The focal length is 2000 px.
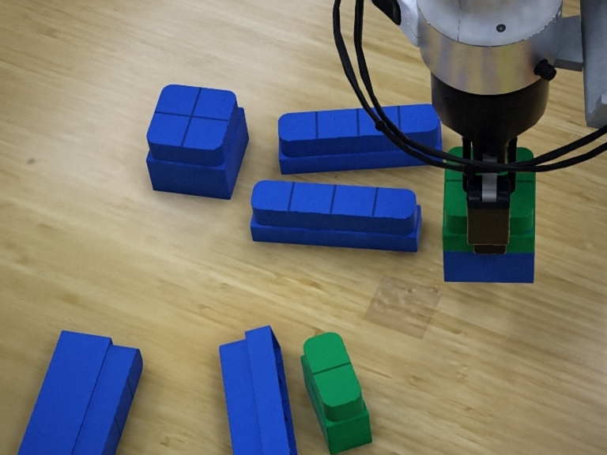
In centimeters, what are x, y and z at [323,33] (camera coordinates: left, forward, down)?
(-1.7, 164.2, -15.9)

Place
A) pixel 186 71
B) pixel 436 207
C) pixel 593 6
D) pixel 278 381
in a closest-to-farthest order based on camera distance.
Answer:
pixel 593 6 → pixel 278 381 → pixel 436 207 → pixel 186 71

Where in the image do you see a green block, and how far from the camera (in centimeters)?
(330, 410), 136.4 centimeters

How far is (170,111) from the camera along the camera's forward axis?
5.017 ft

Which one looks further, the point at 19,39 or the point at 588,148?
the point at 19,39

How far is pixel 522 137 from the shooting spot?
5.113ft

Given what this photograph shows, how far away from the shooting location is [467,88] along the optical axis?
1215mm

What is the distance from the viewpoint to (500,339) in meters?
1.45

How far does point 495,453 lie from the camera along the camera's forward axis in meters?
1.39

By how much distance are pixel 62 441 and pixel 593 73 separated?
457mm

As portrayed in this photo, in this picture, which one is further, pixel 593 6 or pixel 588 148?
pixel 588 148

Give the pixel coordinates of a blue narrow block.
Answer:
[248,361]

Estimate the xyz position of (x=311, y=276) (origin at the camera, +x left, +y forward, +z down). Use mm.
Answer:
(-6, 1498, 36)

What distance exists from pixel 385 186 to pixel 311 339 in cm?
19.3

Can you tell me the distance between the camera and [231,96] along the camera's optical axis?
1.53 meters

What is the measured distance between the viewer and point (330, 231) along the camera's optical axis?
1.50 metres

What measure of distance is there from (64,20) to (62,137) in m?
0.13

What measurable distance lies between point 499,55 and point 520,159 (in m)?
0.19

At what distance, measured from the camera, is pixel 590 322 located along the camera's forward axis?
1451 millimetres
